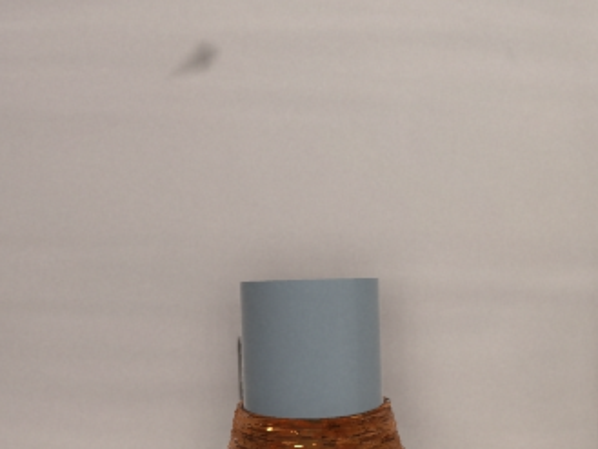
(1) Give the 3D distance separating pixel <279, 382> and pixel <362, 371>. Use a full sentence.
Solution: Pixel <279, 382> and pixel <362, 371> are 1.4 cm apart.
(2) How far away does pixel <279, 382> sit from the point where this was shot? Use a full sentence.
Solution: Pixel <279, 382> appears at a camera distance of 8.7 cm.
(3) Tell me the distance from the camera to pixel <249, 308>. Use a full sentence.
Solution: In this image, the depth of pixel <249, 308> is roughly 9.2 cm.
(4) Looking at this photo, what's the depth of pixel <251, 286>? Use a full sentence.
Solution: By my estimate, pixel <251, 286> is 9.2 cm from the camera.
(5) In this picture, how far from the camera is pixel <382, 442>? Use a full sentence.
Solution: The picture puts pixel <382, 442> at a depth of 8.8 cm.
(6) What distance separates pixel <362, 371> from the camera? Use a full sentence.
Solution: From the lens, pixel <362, 371> is about 8.9 cm away.
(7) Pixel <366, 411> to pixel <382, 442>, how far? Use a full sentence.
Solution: The Euclidean distance from pixel <366, 411> to pixel <382, 442> measures 0.6 cm.
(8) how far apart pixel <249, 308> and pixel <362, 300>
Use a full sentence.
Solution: The actual distance between pixel <249, 308> and pixel <362, 300> is close to 1.9 cm.
